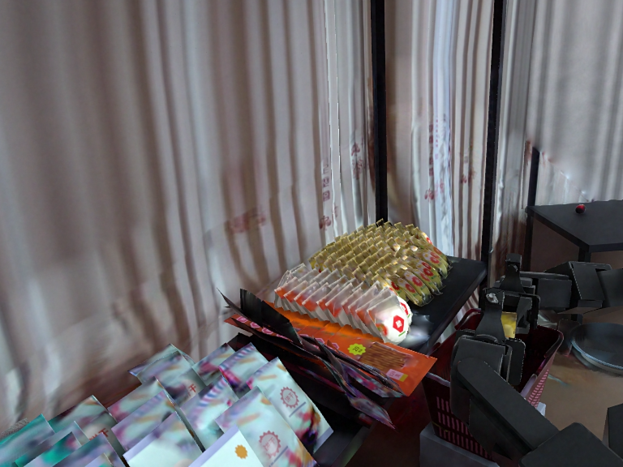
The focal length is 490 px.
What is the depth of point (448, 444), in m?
1.216
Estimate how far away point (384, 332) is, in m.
1.018
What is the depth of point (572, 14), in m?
1.695
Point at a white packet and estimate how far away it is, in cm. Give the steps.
Location: (272, 377)
Edges: (259, 368), (325, 440)
Apparent size = √((325 − 259)² + (440 − 368)²) = 98 px
Physical size ≈ 15.5 cm
Depth = focal length × physical size ÷ apparent size = 490 × 15.5 ÷ 98 = 77.5 cm
